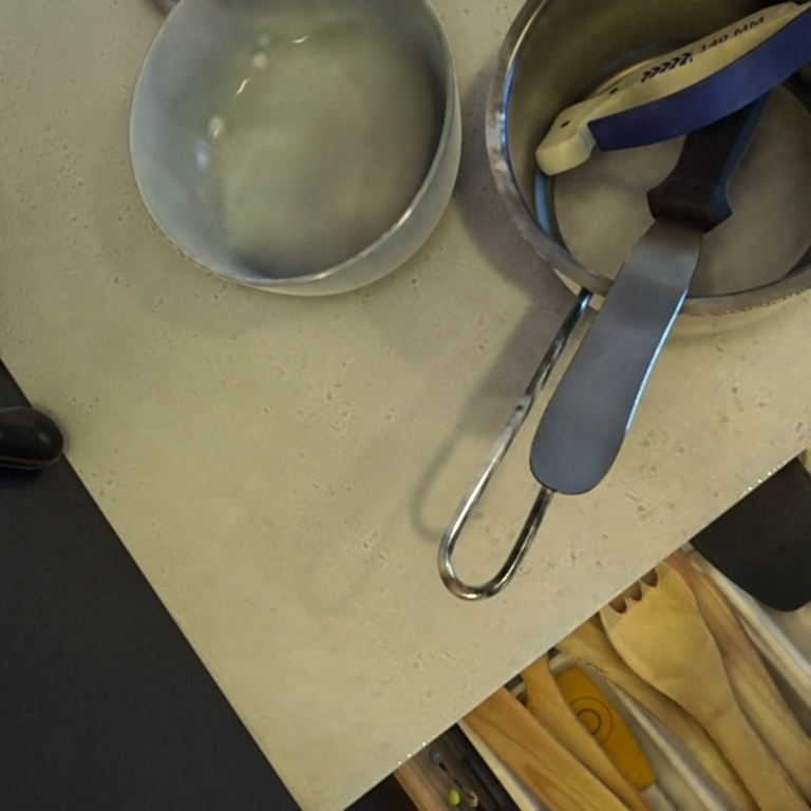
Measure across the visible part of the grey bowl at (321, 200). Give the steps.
True size ≈ 17.9 cm
Opposite edges: (128, 147), (460, 147)
Size in pixels = 460 - 128 = 332 px
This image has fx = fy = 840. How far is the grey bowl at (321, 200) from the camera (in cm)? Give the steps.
Distance from the camera = focal length * true size / size in pixels = 840 * 17.9 / 332 = 45.3 cm
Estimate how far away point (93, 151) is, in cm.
53.4
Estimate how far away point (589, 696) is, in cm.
56.8
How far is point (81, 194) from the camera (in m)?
0.533
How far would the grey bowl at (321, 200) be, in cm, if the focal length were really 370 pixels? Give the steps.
Distance from the camera = focal length * true size / size in pixels = 370 * 17.9 / 332 = 19.9 cm
